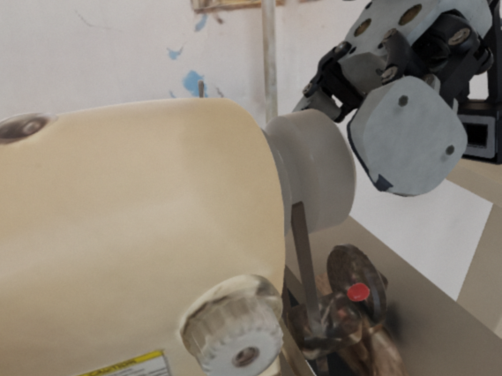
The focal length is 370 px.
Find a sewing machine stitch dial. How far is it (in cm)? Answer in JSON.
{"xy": [250, 340], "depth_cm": 16.5}
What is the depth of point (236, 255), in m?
0.166
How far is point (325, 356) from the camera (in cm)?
29.6
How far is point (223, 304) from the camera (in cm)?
16.9
